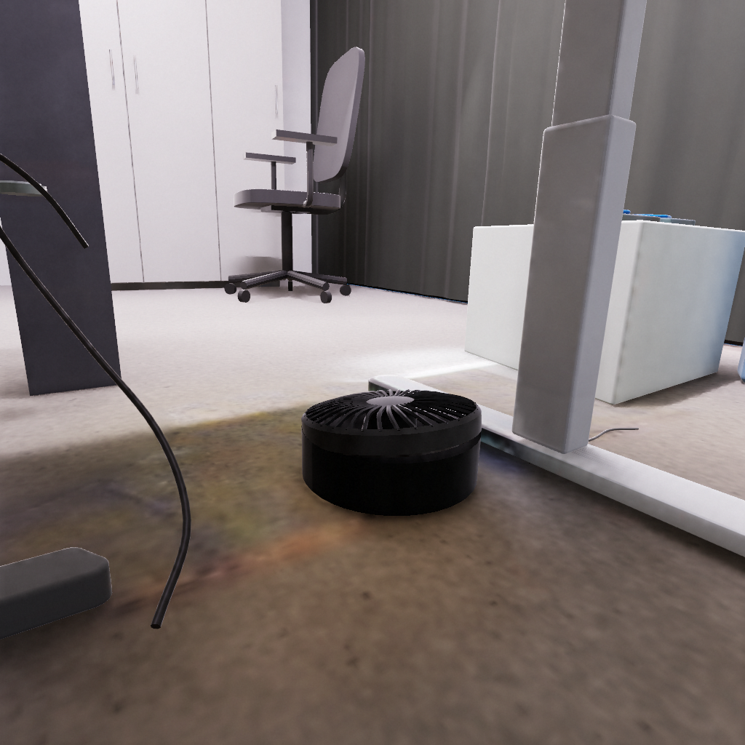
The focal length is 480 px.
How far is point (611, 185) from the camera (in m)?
0.484
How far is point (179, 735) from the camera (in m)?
0.264
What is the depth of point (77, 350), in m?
0.834
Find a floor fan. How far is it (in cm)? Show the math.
Location: (434, 466)
Endpoints: (302, 452), (479, 452)
Apparent size = 479 − 302 = 177 px
Physical size ≈ 19.2 cm
Depth = focal length × physical size ÷ apparent size = 480 × 19.2 ÷ 177 = 52.1 cm
